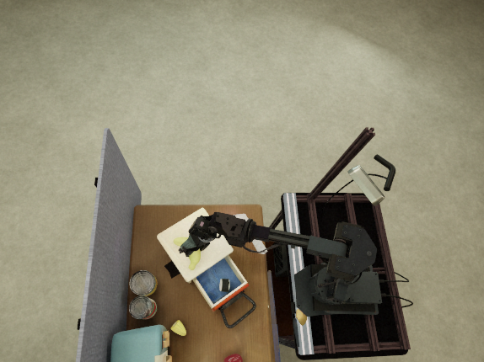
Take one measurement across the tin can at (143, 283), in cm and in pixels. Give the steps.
Physical span ≈ 7.1 cm
Edge pixels: (130, 283), (157, 283)
Span in the image = 157 - 130 = 27 px
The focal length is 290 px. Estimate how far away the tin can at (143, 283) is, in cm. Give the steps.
Distance from the camera = focal length × physical span / span in the image = 290 × 7.1 / 27 = 76.3 cm
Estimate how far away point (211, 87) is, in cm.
190.2
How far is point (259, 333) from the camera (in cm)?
81.5
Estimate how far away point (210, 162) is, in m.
1.724
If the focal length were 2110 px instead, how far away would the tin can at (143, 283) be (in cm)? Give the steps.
Distance from the camera = focal length × physical span / span in the image = 2110 × 7.1 / 27 = 554.9 cm
